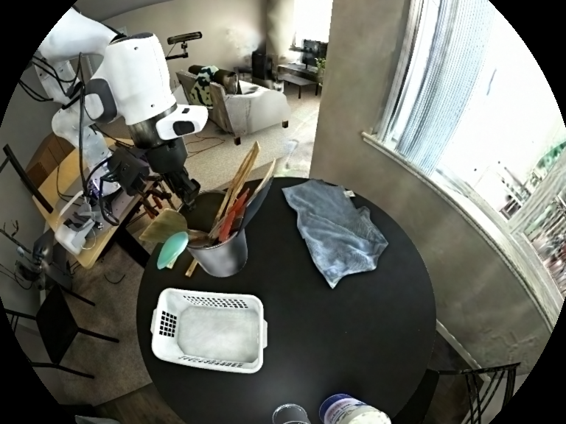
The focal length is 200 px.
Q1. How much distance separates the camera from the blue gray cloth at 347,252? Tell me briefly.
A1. Roughly 26 inches.

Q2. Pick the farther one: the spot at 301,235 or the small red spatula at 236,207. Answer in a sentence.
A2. The spot at 301,235 is the farther one.

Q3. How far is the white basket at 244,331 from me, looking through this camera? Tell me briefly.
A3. Maybe 20 inches.

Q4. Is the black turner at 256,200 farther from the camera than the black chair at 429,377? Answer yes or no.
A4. no

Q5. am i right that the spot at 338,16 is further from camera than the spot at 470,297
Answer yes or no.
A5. no

